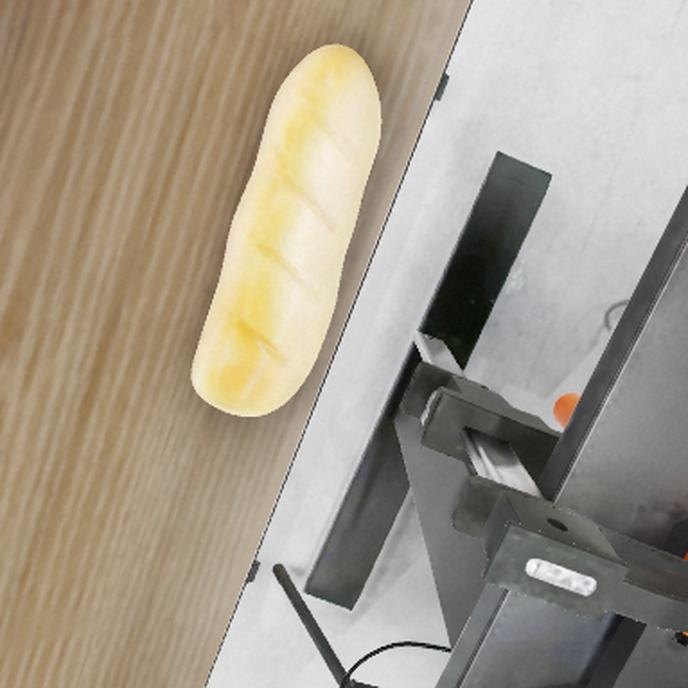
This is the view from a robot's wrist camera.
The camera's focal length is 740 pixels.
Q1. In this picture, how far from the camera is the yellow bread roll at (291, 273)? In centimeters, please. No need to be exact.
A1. 19

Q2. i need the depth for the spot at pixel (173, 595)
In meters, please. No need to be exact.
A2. 0.24

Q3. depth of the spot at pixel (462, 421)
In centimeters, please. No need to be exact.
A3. 27

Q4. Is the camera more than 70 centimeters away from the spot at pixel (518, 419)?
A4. No

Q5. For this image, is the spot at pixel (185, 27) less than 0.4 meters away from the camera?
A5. Yes

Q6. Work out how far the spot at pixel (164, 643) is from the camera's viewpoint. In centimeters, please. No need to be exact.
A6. 24

